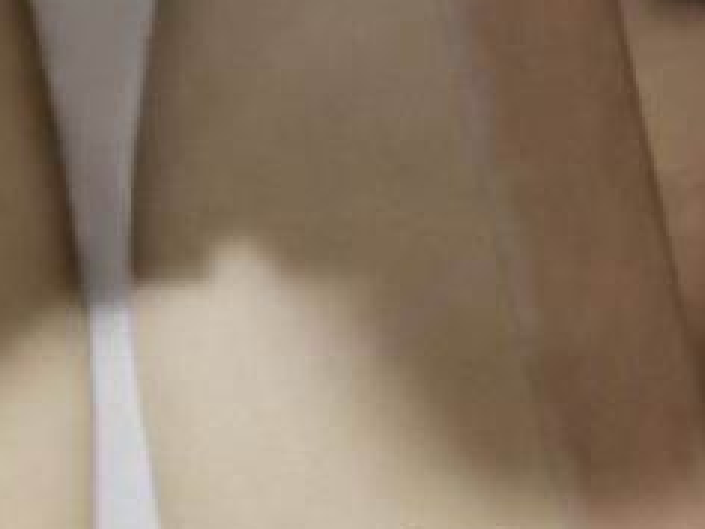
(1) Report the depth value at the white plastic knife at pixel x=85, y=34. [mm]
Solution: 209 mm
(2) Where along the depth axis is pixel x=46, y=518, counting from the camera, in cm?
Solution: 23.1 cm
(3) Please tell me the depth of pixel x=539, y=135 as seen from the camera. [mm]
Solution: 226 mm
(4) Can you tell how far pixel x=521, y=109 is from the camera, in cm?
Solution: 22.4 cm
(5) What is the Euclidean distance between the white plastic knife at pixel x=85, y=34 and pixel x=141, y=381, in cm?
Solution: 4.8 cm
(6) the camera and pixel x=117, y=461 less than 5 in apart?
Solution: no
